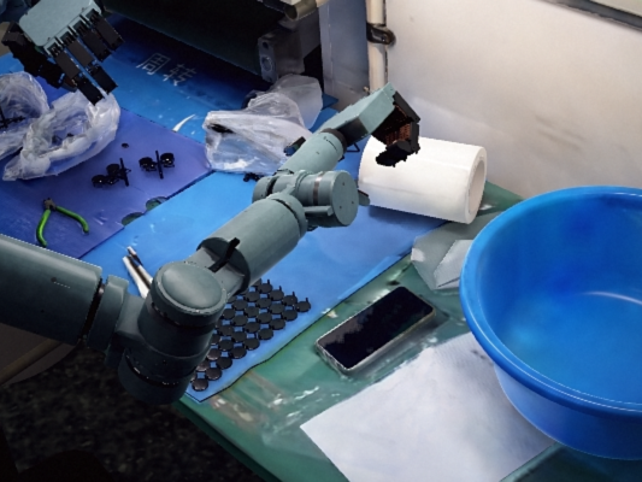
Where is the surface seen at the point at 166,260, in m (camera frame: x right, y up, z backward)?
(-0.228, -0.029, -1.638)

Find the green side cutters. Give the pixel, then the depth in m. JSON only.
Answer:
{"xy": [64, 211], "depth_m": 1.730}

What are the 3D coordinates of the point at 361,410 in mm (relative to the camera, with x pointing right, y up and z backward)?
(51, -211, -1388)

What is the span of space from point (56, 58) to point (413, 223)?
22.91 inches

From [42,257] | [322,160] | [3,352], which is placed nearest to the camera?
[42,257]

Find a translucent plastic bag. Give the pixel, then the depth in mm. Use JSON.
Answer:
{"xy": [53, 131], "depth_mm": 1894}

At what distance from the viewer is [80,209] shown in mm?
1746

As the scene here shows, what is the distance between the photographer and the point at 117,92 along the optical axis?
2021 mm

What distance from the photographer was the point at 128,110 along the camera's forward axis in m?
1.970

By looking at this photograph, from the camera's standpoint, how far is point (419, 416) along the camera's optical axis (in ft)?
4.508

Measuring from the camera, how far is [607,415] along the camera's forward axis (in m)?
1.170

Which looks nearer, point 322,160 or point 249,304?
point 322,160

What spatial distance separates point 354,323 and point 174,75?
0.767 meters

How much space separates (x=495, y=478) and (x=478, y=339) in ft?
0.546

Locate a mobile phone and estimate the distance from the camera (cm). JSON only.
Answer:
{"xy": [405, 315], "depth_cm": 150.2}

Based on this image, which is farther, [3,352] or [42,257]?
[3,352]

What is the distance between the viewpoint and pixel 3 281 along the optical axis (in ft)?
3.382

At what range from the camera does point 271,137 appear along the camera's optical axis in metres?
1.774

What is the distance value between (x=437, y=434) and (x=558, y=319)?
25.7 centimetres

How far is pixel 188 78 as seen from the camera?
2.041 metres
